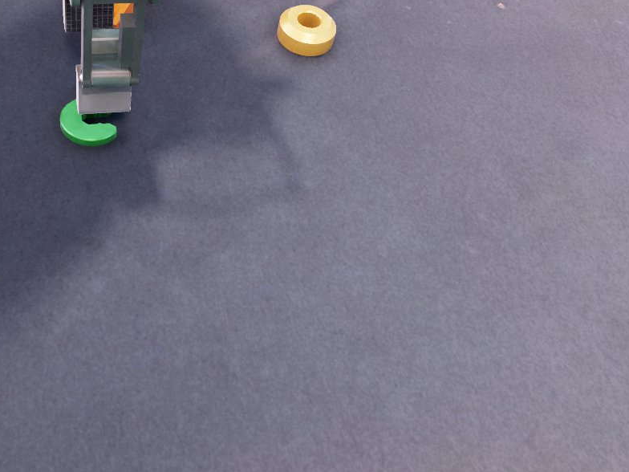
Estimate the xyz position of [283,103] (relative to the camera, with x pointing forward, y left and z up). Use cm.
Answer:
(38.4, 1.3, 5.6)

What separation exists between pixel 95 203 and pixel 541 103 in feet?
0.678

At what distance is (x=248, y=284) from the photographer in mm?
326

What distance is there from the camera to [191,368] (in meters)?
0.301

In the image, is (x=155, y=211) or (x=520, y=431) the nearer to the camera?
(x=520, y=431)

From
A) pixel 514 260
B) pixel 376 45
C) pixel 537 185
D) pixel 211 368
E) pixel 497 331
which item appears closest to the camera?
pixel 211 368

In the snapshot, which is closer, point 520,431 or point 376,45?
point 520,431

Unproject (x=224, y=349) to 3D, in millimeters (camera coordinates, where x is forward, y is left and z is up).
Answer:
(308, 30, -38)

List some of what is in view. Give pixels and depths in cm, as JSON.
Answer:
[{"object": "circlip", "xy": [75, 131], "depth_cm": 34.7}, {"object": "roller", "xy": [302, 38], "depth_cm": 39.5}]

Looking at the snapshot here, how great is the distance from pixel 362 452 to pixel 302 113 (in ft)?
0.494

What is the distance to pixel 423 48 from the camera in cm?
42.5

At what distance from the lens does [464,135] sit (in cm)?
39.5

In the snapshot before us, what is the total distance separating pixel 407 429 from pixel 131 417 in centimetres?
9.0

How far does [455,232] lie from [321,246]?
55 mm

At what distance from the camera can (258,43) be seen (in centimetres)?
40.5

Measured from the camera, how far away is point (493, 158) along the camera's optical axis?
1.279ft

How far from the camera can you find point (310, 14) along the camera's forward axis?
15.97 inches

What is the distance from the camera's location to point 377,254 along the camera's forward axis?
346 mm
